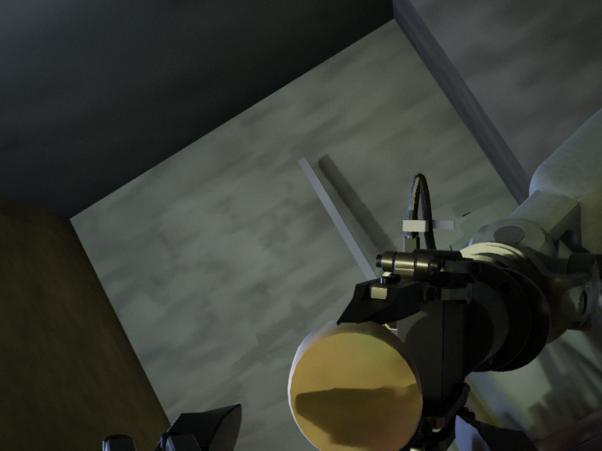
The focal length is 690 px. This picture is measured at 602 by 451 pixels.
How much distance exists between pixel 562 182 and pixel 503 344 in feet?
0.633

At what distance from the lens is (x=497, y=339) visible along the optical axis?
38.3 centimetres

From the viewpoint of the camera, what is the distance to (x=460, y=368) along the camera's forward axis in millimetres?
364

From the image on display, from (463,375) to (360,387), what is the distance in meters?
0.131

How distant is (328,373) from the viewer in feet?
0.840

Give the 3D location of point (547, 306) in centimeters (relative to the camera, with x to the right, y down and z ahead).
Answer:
(14.6, 4.8, 41.2)

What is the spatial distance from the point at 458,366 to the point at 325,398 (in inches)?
5.03

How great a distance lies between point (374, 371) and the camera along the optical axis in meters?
0.255

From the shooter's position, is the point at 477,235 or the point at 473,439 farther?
the point at 477,235

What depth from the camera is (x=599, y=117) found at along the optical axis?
608mm

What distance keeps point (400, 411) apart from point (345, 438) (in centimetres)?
2.3

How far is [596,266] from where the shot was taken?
1.675ft

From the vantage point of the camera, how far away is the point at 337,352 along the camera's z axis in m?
0.255

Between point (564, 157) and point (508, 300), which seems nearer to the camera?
point (508, 300)

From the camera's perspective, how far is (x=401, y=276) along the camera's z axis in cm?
31.6

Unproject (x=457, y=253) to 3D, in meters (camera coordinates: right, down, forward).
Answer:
(0.079, 0.014, 0.352)

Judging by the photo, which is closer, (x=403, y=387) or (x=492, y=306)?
(x=403, y=387)
